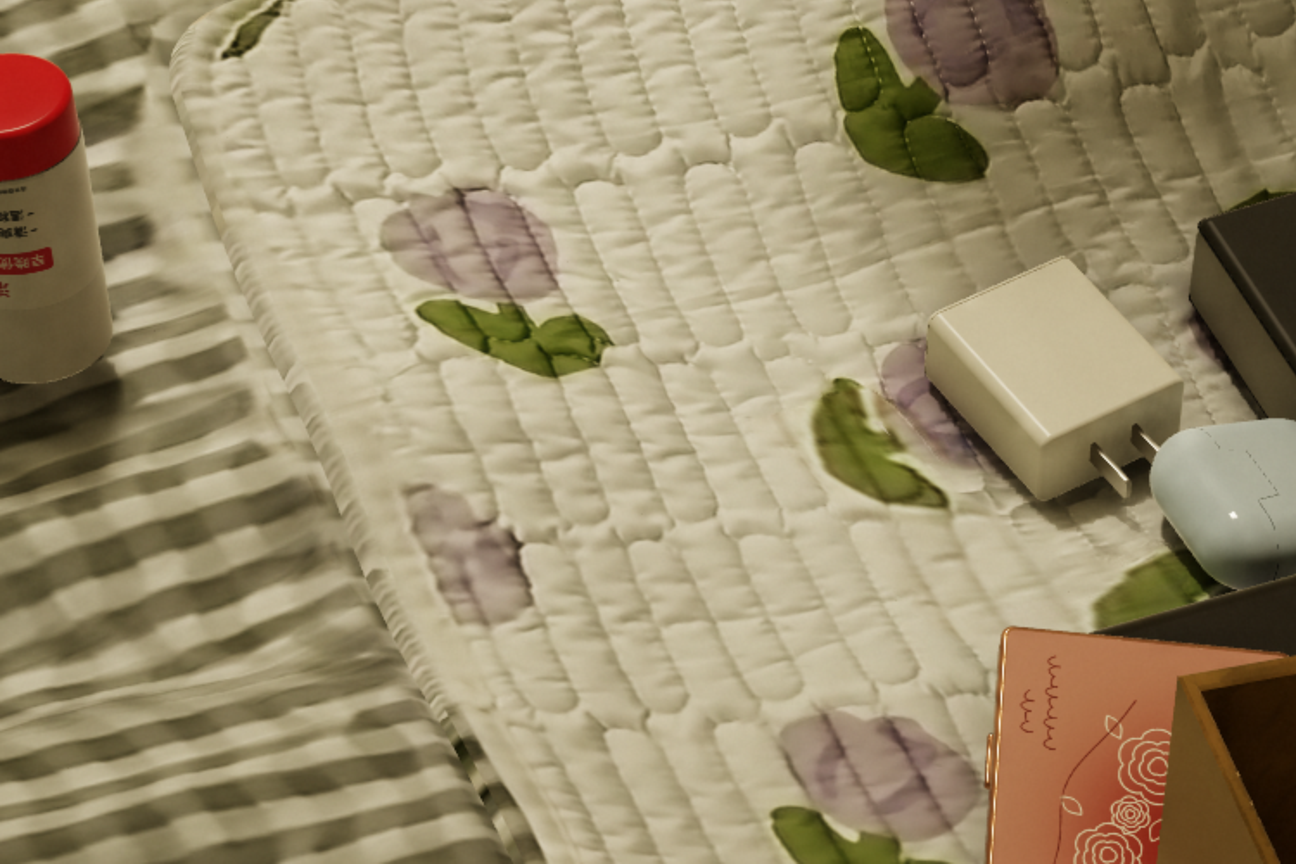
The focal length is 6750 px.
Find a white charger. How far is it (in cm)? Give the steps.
Location: (1016, 362)
Edges: (978, 293), (1130, 461)
Apparent size = √((1130 − 978)² + (461 − 293)²) = 227 px
Physical size ≈ 5.8 cm
Depth = focal length × physical size / apparent size = 6750 × 5.8 / 227 = 172.5 cm
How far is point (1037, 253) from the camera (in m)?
1.757
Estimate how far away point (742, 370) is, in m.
1.718
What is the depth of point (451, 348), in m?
1.684
